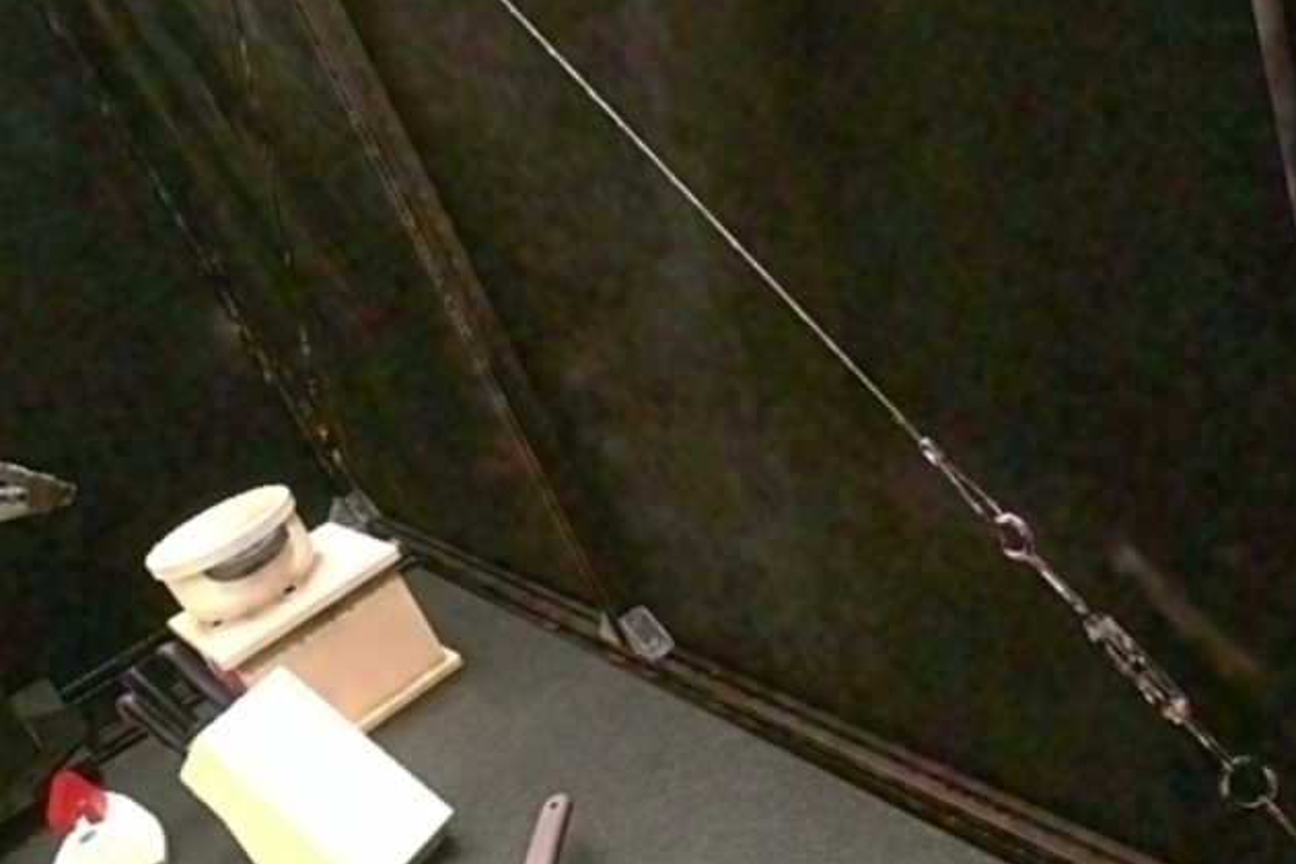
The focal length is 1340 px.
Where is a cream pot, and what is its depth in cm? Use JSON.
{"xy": [204, 574], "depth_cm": 96.3}
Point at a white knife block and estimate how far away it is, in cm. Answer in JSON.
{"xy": [326, 836], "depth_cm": 77.5}
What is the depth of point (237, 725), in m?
0.780
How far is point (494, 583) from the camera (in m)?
1.111
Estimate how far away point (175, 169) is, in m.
1.226
